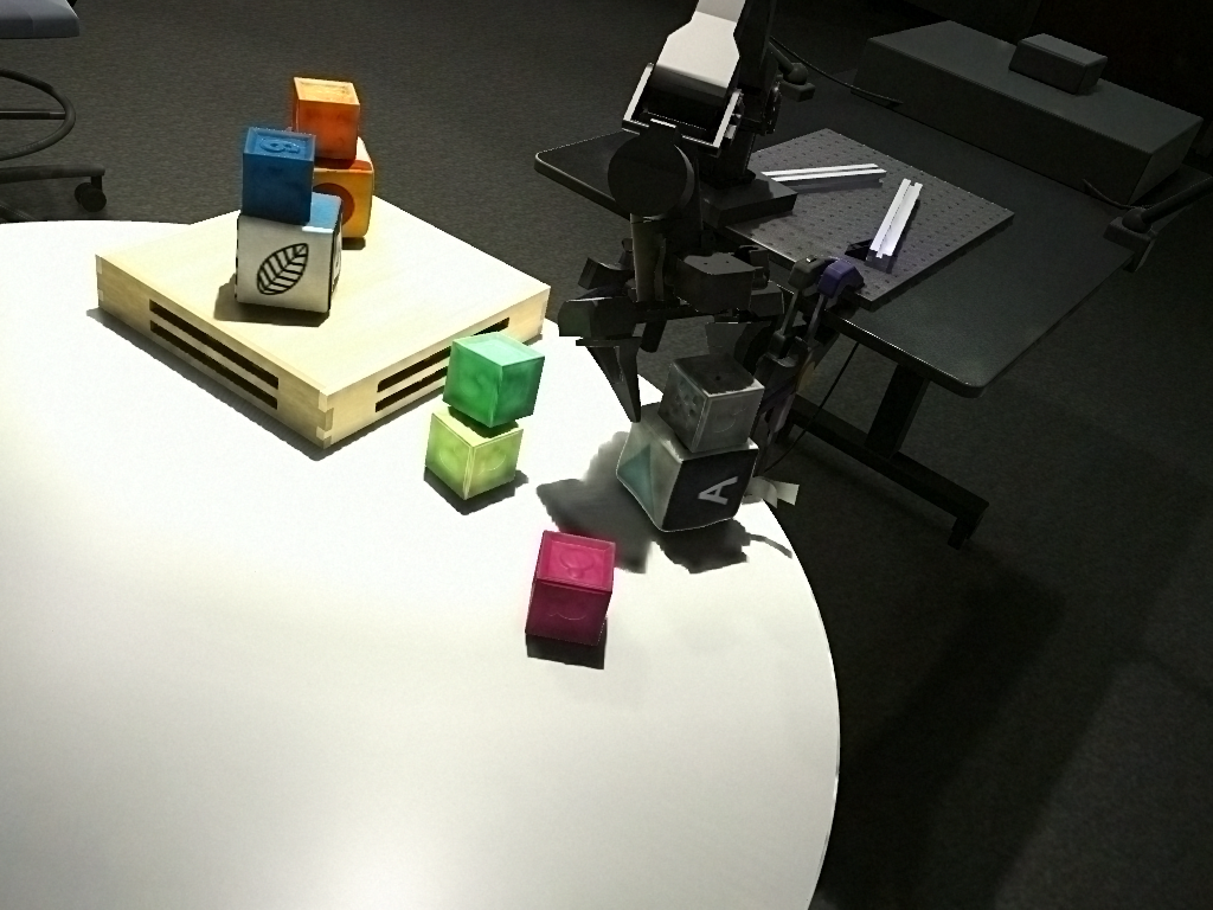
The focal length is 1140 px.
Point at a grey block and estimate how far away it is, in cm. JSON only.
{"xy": [713, 403], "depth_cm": 86.7}
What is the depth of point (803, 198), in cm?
141.4
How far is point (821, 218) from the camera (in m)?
1.373
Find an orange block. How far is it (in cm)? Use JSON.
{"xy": [338, 138], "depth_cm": 105.0}
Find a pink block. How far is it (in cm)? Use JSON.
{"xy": [577, 588], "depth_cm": 78.0}
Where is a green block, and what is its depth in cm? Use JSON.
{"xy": [502, 372], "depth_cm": 88.0}
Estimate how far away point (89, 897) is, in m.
0.592
